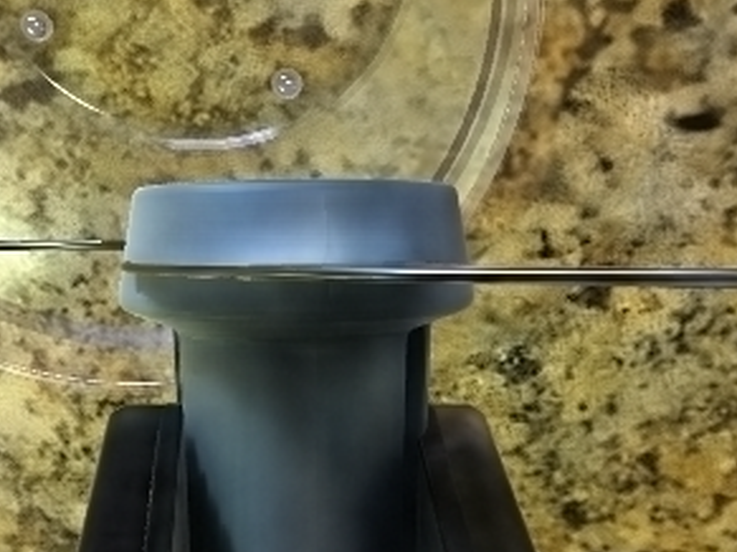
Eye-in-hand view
* **distance from camera to the food processor blade @ column 310, row 322 (inches):** 2.6
* **distance from camera to pixel column 725, row 343 (inches):** 11.8
* **distance from camera to pixel column 720, row 500 (inches):** 13.0
* **distance from camera to pixel column 710, row 41 (inches):** 10.1
* **distance from camera to pixel column 495, row 325 (inches):** 11.6
